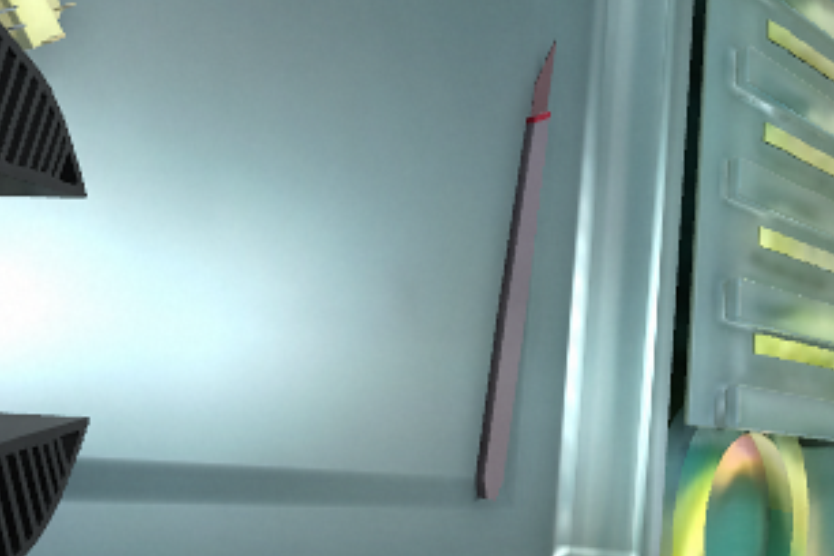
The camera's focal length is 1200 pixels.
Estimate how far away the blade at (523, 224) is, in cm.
32.9
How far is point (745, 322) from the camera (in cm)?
39.0
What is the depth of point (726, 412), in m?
0.382
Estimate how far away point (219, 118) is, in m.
0.249
